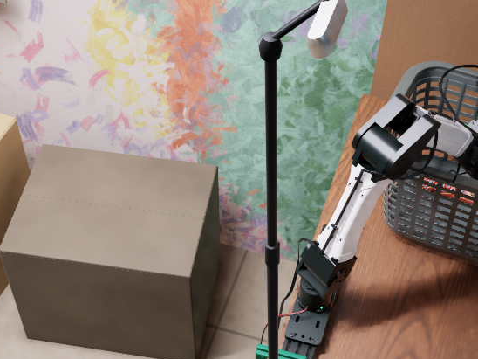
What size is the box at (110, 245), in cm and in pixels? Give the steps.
True size ~ 55.9 cm
Edge pixels: (95, 349), (125, 153)
Size in pixels = sqrt((125 - 95)**2 + (349 - 153)**2) = 198 px
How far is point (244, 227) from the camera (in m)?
2.804
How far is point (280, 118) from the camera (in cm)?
241.1
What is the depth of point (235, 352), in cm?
265.1
